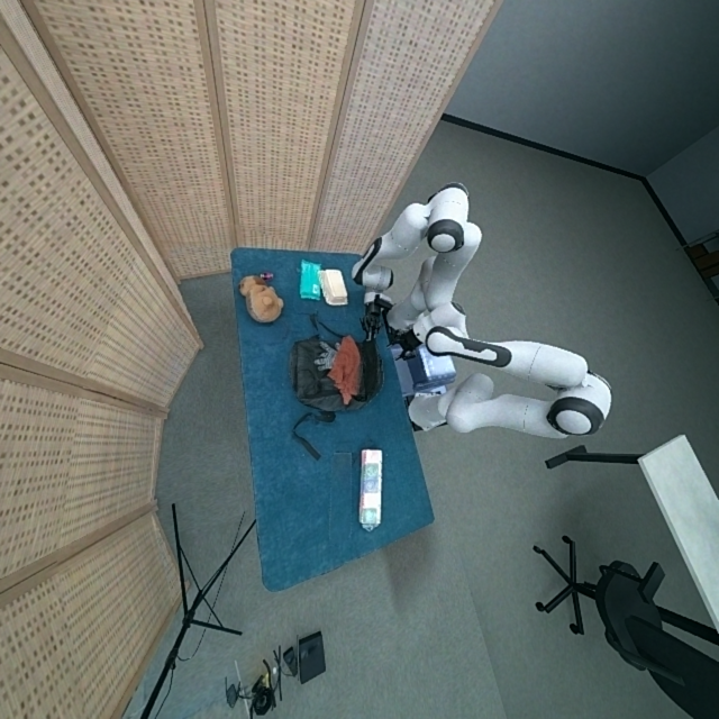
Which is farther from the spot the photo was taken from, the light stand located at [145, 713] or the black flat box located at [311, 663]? black flat box
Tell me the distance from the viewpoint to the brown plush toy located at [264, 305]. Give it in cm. 103.1
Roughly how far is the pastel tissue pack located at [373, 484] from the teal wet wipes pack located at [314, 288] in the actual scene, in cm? 91.9
